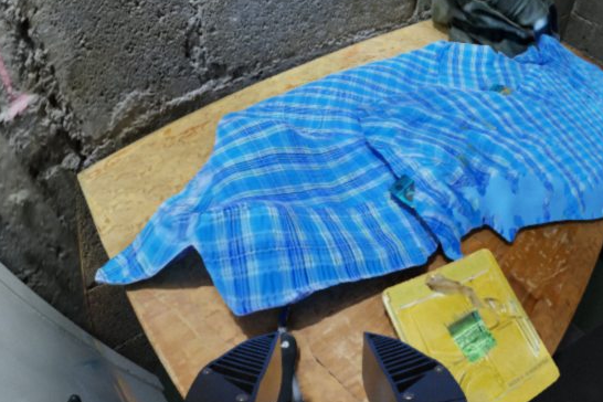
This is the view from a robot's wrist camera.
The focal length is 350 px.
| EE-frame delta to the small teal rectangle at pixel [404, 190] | Right 72 millimeters, up 75 millimeters, forward 132 millimeters |
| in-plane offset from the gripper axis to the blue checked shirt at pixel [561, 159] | Right 258 millimeters, up 106 millimeters |
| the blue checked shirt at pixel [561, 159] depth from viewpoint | 305 millimeters |
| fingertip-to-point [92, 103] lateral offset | Left 238 millimeters |
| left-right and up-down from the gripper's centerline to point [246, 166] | Left 57 millimeters, up 95 millimeters |
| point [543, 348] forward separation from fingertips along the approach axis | 50 millimeters |
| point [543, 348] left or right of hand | Right |
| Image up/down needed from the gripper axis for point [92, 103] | Up |
